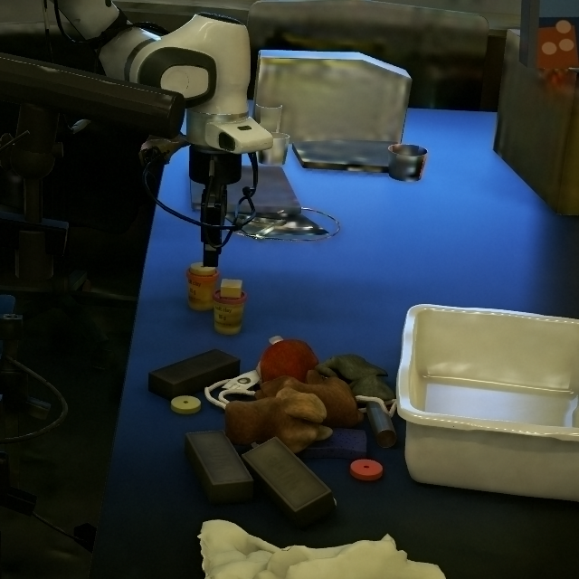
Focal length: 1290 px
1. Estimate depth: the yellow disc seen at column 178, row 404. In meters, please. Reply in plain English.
The range from the camera to the yellow disc seen at column 178, row 404 is 1.64 meters.
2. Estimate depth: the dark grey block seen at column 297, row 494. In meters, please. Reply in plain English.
The range from the camera to the dark grey block seen at column 297, row 494 is 1.40 meters.
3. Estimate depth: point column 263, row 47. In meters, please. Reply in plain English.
The range from the camera to point column 263, row 47 is 3.49 meters.
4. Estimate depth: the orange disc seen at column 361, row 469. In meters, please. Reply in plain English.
The range from the camera to the orange disc seen at column 361, row 469 is 1.51 meters.
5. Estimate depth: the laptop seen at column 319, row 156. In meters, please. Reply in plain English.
The range from the camera to the laptop seen at column 319, row 156 is 2.85 meters.
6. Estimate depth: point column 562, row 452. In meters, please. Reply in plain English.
The range from the camera to point column 562, row 452 is 1.45 meters.
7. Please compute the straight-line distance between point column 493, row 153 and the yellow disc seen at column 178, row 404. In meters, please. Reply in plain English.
The direct distance between point column 493, row 153 and the yellow disc seen at column 178, row 404 works out to 1.61 meters.
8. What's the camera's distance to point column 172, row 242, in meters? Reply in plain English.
The camera is separated from point column 172, row 242 by 2.27 meters.
